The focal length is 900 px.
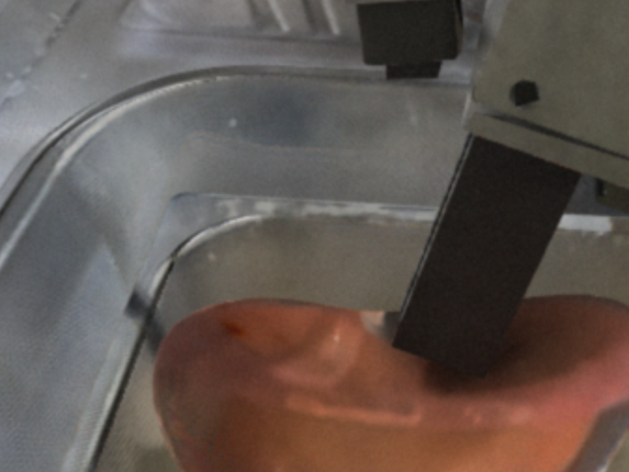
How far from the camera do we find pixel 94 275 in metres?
0.44

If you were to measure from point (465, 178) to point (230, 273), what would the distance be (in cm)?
20.2

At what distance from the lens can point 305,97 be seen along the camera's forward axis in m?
0.43

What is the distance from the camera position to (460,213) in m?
0.23

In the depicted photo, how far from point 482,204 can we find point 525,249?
0.02 m

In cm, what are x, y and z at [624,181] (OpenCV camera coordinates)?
(5.6, -1.0, 15.9)

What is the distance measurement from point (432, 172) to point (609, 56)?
0.971 ft

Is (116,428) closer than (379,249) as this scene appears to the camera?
Yes

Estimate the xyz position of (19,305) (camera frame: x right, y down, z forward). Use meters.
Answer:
(-0.118, 0.027, 0.377)

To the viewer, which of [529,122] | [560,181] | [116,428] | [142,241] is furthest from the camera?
[142,241]

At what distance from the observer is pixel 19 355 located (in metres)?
0.38

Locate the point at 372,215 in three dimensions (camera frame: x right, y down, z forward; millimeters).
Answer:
(25, -9, 394)

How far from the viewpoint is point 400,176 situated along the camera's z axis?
0.45m

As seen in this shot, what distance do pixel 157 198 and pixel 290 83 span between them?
88 millimetres

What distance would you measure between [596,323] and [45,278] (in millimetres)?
241

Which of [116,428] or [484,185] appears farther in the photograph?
[116,428]

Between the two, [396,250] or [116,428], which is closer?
[116,428]

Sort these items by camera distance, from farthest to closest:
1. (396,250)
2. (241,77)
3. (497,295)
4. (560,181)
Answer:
(241,77)
(396,250)
(497,295)
(560,181)

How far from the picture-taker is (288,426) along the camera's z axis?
276 mm

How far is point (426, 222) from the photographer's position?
1.279 feet

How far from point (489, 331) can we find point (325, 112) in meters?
0.21

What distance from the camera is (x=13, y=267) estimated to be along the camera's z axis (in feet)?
1.22

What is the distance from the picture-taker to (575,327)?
25.5 centimetres
